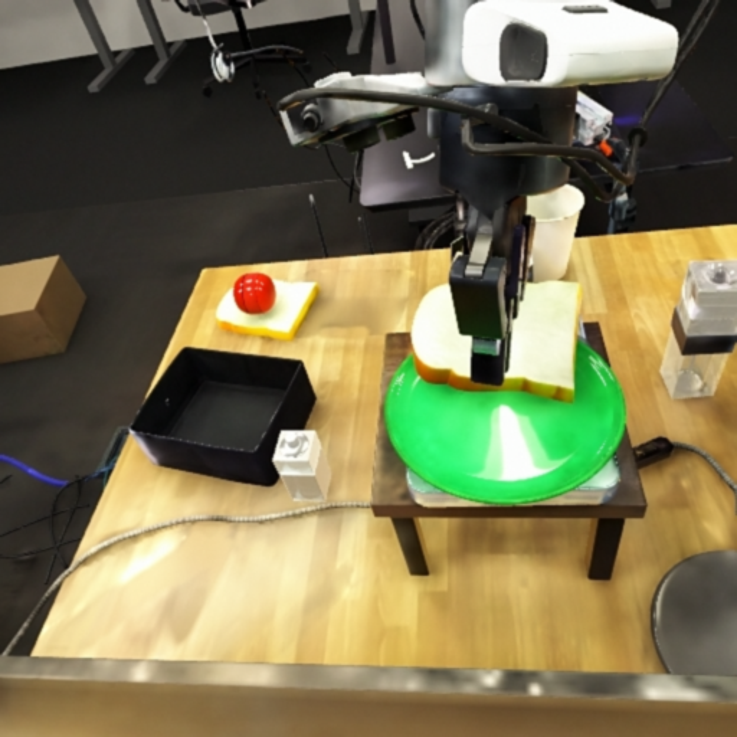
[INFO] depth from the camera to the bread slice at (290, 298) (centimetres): 86
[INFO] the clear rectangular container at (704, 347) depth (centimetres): 59
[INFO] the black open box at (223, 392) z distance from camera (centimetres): 76
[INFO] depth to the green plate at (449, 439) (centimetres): 44
